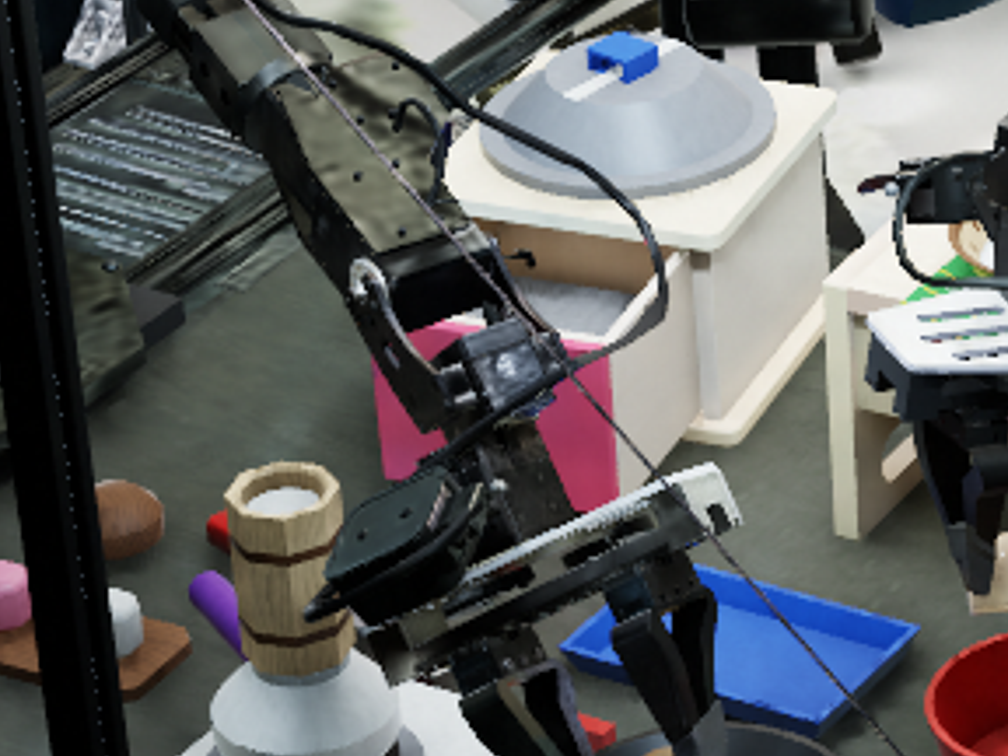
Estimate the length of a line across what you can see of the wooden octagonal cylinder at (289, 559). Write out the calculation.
Actual span ≈ 8.5 cm
Endpoints: (278, 462), (302, 675)
Span in pixels = √((302 - 278)² + (675 - 462)²) = 214 px
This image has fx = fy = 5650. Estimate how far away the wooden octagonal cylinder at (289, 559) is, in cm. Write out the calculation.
Distance from the camera = focal length × actual span / span in pixels = 5650 × 8.5 / 214 = 224.4 cm
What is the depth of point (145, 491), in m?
2.503
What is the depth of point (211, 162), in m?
2.828
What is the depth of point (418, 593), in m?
2.039
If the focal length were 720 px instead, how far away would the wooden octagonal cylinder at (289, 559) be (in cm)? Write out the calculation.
Distance from the camera = focal length × actual span / span in pixels = 720 × 8.5 / 214 = 28.6 cm
